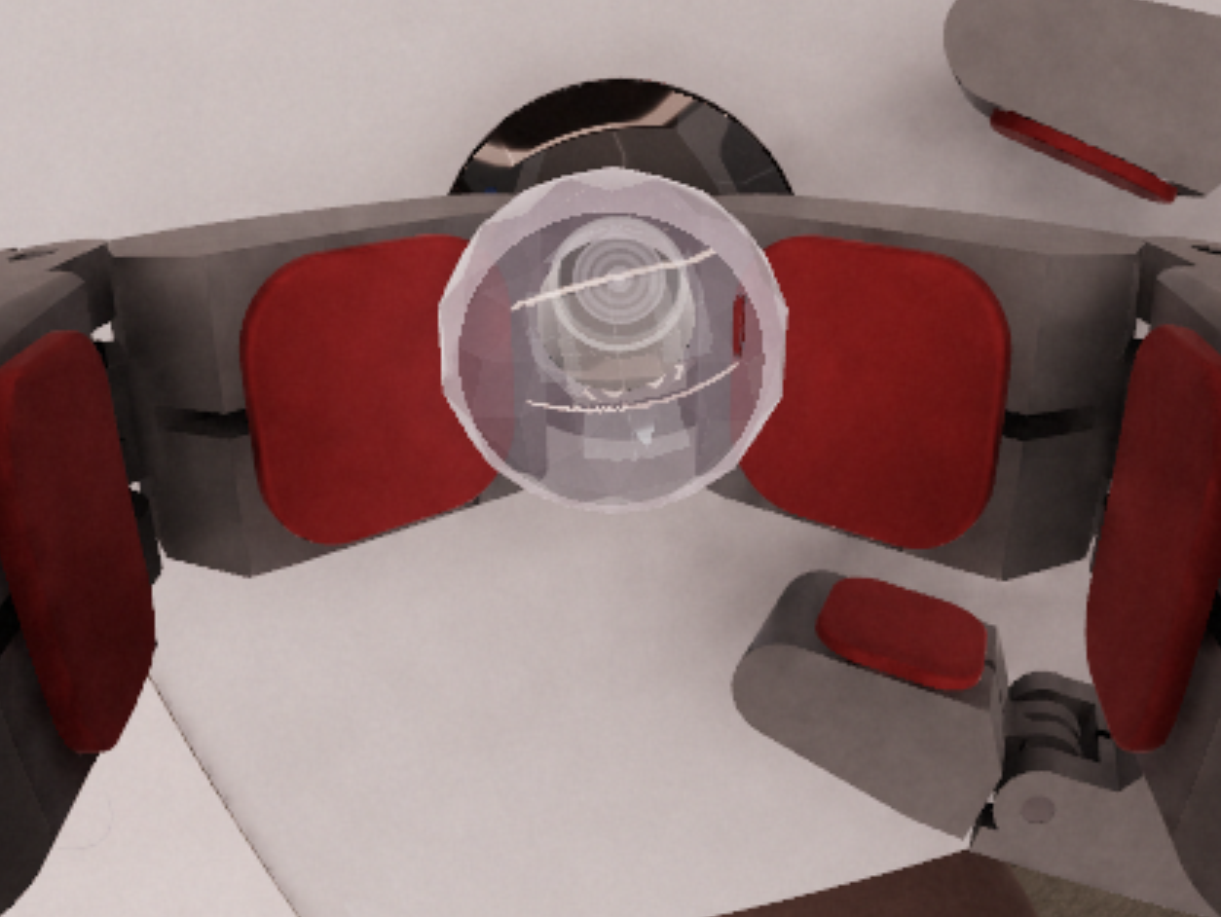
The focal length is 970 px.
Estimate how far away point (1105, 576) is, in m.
0.074
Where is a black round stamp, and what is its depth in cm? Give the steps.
Pixel: (655, 287)
Edges: (447, 287), (785, 304)
Apparent size = sqrt((785 - 447)**2 + (304 - 287)**2) = 338 px
Real size ~ 3.2 cm
Depth = focal length * real size / apparent size = 970 * 3.2 / 338 = 9.2 cm
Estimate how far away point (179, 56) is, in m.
0.153
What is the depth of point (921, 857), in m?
0.252
